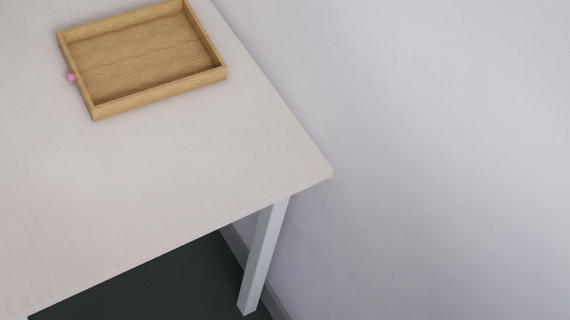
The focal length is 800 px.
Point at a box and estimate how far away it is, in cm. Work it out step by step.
Location: (160, 63)
Edge pixels: (67, 79), (207, 34)
Span in pixels = √((207 − 67)² + (79 − 34)²) = 147 px
Actual span ≈ 30.5 cm
Distance from the camera = focal length × actual span / span in pixels = 800 × 30.5 / 147 = 166.0 cm
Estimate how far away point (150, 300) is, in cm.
216.0
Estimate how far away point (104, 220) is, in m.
1.45
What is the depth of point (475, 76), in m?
1.06
